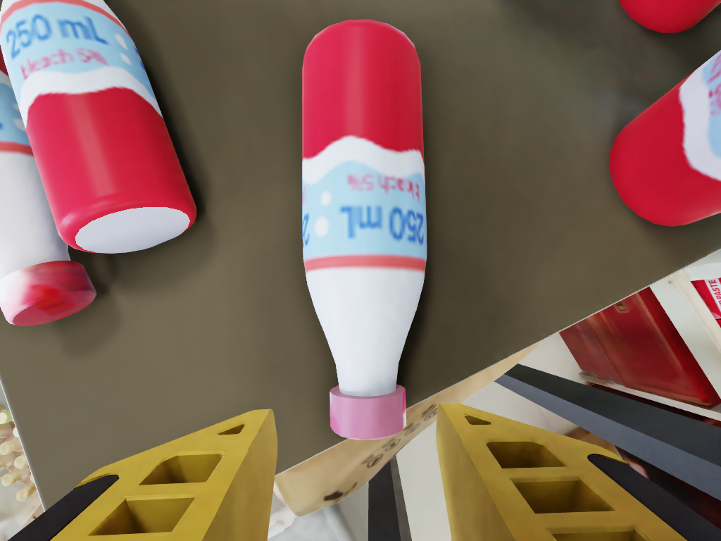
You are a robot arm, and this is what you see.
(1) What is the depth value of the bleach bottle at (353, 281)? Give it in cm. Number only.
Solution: 11.2
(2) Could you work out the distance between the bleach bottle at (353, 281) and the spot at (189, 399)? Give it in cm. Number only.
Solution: 9.0
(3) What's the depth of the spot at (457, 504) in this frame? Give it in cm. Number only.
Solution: 7.3
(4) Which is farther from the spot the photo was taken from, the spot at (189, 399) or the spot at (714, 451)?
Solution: spot at (714, 451)
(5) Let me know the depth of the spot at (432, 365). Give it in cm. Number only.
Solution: 14.6
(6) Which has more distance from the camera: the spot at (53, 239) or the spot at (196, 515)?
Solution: spot at (53, 239)
